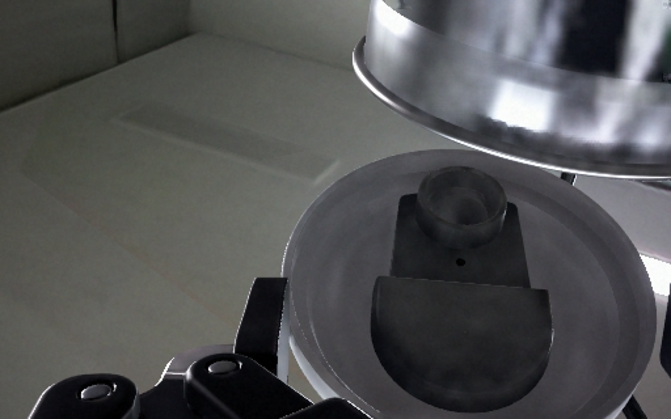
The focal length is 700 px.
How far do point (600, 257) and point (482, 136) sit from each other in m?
0.078

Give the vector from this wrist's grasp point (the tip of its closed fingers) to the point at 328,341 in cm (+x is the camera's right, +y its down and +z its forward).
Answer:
(-3.2, 1.1, 0.2)

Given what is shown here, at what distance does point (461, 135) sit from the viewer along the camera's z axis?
0.391 ft

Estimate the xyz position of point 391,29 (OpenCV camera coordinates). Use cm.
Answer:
(1.0, -3.3, 12.8)

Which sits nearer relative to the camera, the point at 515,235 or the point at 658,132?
the point at 658,132

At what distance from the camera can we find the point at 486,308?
0.163 meters

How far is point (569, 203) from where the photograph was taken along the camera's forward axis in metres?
0.187

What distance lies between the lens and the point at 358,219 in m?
0.193

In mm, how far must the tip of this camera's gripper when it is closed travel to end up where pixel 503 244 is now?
24

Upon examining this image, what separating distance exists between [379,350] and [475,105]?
0.067 metres

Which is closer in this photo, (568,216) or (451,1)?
(451,1)

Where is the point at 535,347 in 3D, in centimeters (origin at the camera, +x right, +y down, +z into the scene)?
(4.4, 3.1, 15.6)

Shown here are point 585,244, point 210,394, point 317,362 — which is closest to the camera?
point 210,394

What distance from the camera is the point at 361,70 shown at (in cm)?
13.9

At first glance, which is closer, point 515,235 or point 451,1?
point 451,1

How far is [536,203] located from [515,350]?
0.168 feet

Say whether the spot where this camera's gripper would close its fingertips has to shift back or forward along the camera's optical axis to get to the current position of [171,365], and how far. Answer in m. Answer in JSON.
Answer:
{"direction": "back", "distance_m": 0.047}

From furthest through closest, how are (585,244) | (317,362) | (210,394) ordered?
(585,244)
(317,362)
(210,394)

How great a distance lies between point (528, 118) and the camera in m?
0.114

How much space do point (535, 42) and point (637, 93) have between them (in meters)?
0.018

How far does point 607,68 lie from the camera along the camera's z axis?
4.24 inches

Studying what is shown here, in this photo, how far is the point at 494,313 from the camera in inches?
6.37

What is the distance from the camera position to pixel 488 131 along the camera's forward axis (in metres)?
0.119

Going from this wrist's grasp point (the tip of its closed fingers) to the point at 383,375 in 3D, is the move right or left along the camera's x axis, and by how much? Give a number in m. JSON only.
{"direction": "left", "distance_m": 0.020}

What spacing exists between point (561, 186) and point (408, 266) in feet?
0.153

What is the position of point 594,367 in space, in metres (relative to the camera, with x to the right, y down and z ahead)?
(0.061, 0.037, 0.164)
